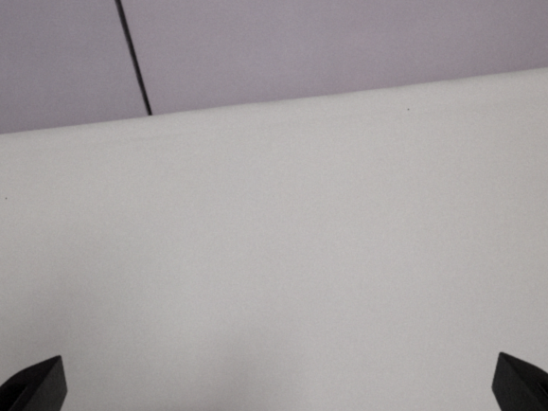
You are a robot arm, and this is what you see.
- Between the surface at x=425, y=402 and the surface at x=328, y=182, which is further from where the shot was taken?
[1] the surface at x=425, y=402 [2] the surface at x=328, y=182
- [2]
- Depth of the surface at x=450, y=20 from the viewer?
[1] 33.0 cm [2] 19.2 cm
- [1]
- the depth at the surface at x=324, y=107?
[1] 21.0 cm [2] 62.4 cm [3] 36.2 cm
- [3]
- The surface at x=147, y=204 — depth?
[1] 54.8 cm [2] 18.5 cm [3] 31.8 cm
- [3]
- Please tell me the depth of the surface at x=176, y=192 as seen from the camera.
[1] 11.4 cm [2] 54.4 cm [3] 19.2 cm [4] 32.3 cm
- [4]
